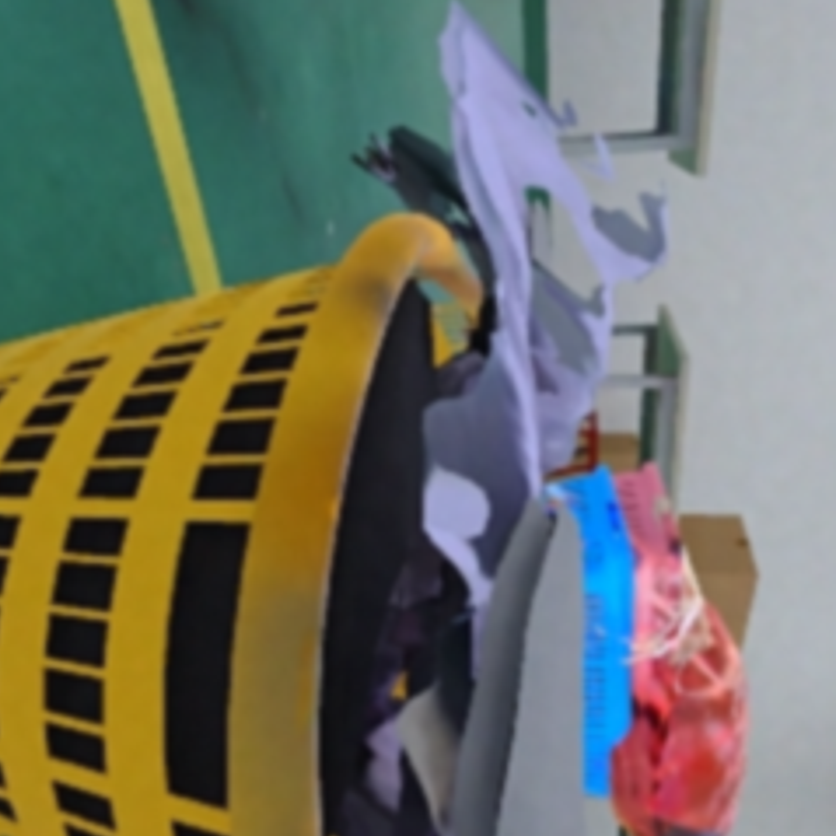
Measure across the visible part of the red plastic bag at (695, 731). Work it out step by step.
Physical size ≈ 17.0 cm
Endpoints: (629, 715), (747, 744)
Size in the image = sqrt((747 - 629)^2 + (744 - 715)^2) = 122 px
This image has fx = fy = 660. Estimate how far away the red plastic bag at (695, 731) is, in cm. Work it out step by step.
Distance = focal length * physical size / size in the image = 660 * 17.0 / 122 = 92.0 cm
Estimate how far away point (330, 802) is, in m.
0.210
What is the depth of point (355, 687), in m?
0.227
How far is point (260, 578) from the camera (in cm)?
18.4
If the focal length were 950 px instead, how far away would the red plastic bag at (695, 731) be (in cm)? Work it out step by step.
Distance = focal length * physical size / size in the image = 950 * 17.0 / 122 = 132.4 cm
